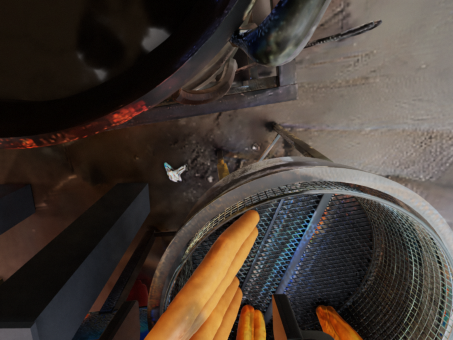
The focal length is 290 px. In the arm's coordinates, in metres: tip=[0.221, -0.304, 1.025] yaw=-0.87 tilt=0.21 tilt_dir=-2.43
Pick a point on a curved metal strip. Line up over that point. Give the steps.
Curved metal strip: pixel (224, 85)
Spot straight below the gripper: (222, 117)
Offset right in the image ≈ 0.014 m
Offset up in the image ≈ 0.118 m
Image right, in the arm's axes = (cos(yaw), sin(yaw)) = (cos(-0.87), sin(-0.87)) = (0.645, -0.764)
Image up, in the arm's axes = (-sin(yaw), cos(yaw)) = (0.764, 0.645)
Move = offset right · image right + offset up · image up = 0.014 · (0.645, -0.764) + 0.118 · (0.764, 0.645) = (0.099, 0.065) m
Goal = tip + move = (0.221, -0.304) + (0.099, 0.065) = (0.320, -0.239) m
Length of the move = √(0.099² + 0.065²) = 0.118 m
Already lined up (within 0.02 m)? 0.118 ≥ 0.02, so no
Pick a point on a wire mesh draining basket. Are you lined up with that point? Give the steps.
Wire mesh draining basket: pixel (329, 187)
Spot straight below the gripper: (222, 117)
Offset right in the image ≈ 0.150 m
Offset up in the image ≈ -0.023 m
Image right, in the arm's axes = (cos(yaw), sin(yaw)) = (cos(-0.87), sin(-0.87)) = (0.645, -0.764)
Image up, in the arm's axes = (-sin(yaw), cos(yaw)) = (0.764, 0.645)
Move = offset right · image right + offset up · image up = 0.150 · (0.645, -0.764) + (-0.023) · (0.764, 0.645) = (0.079, -0.129) m
Goal = tip + move = (0.221, -0.304) + (0.079, -0.129) = (0.300, -0.433) m
Length of the move = √(0.079² + (-0.129)²) = 0.151 m
Lined up (within 0.02 m)? 0.151 ≥ 0.02, so no
